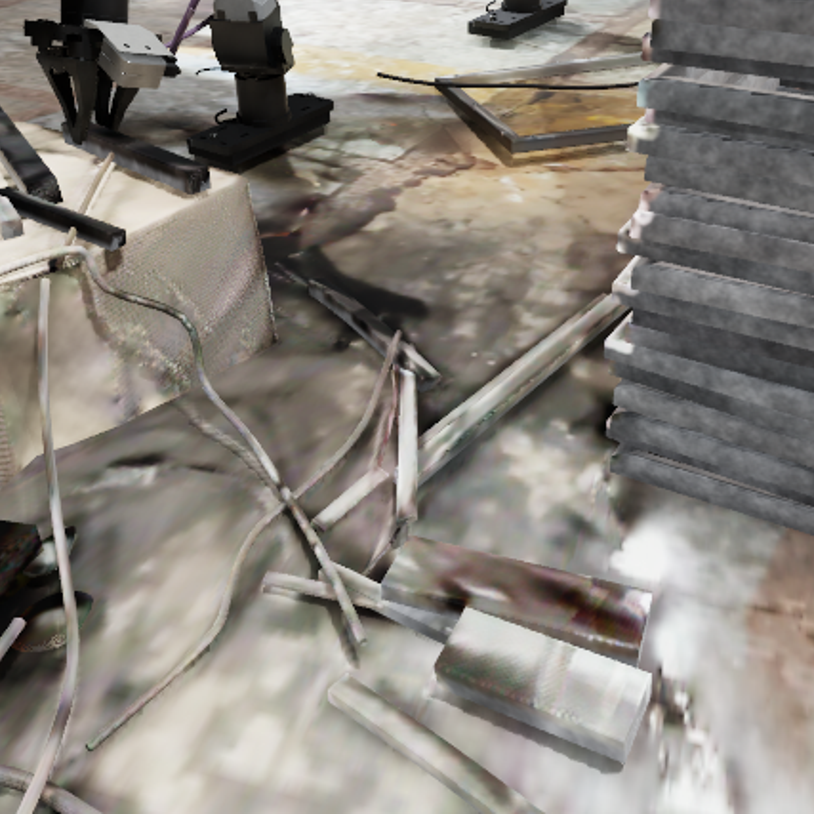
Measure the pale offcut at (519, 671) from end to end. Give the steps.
True size ≈ 11.3 cm
Endpoints: (446, 642), (642, 720)
Size in pixels = √((642 − 446)² + (720 − 642)²) = 211 px
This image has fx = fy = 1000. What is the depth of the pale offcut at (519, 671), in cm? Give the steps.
Distance = focal length × true size / size in pixels = 1000 × 11.3 / 211 = 53.6 cm
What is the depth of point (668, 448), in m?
0.703
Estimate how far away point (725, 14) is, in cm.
54.1
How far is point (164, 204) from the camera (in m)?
0.808
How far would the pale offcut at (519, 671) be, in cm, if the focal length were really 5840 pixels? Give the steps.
Distance = focal length × true size / size in pixels = 5840 × 11.3 / 211 = 312.8 cm
